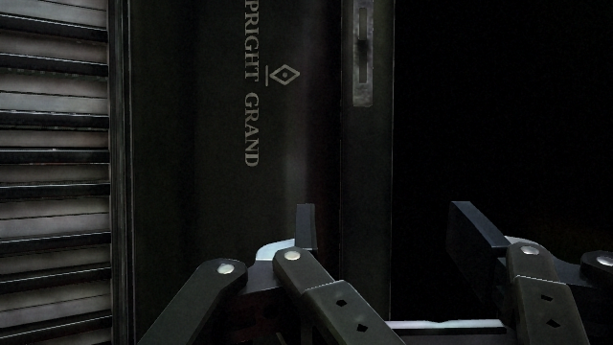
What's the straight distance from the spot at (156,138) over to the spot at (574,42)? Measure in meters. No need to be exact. 0.22 meters
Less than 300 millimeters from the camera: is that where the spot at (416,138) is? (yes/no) Yes
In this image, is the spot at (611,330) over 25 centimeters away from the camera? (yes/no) No
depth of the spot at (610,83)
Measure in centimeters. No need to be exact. 17 centimeters
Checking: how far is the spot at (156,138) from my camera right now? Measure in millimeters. 257 millimeters
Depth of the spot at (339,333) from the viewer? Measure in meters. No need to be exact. 0.08 meters
